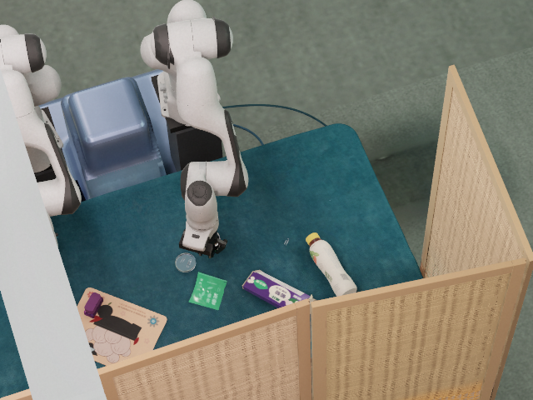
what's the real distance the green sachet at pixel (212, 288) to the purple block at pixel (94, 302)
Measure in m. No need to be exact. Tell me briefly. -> Straight line: 0.3 m.
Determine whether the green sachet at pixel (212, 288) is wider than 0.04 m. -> Yes.
